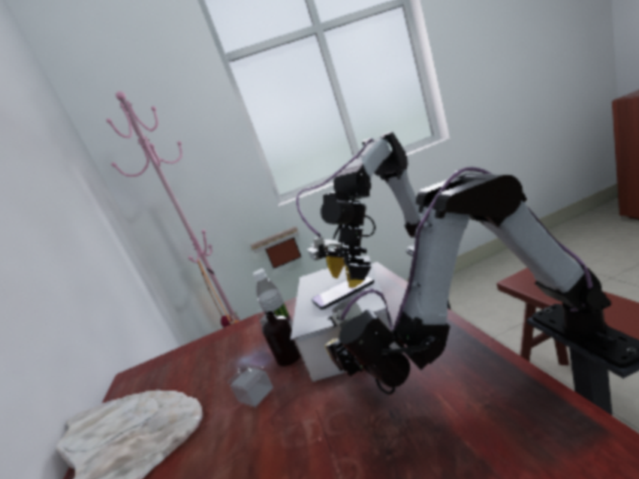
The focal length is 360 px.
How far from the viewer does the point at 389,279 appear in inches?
46.96

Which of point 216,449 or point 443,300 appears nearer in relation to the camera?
point 443,300

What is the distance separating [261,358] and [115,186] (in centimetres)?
154.8

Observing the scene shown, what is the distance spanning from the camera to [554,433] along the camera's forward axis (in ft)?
1.70

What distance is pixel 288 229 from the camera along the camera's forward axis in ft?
7.52

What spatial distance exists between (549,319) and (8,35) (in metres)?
2.30

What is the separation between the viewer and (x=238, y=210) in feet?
7.29

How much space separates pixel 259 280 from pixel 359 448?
504 millimetres

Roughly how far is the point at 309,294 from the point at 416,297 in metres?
0.46

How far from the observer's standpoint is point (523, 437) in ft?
1.73

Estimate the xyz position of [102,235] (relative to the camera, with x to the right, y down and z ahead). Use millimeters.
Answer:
(-993, -4, 1660)

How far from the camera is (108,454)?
29.45 inches

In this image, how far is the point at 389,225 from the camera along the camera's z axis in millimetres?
2493

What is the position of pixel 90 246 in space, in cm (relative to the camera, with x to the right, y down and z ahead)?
(-94.6, 4.0, 149.8)

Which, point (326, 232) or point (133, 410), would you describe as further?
point (326, 232)

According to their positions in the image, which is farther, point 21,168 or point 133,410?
point 21,168

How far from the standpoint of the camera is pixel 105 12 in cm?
188.3
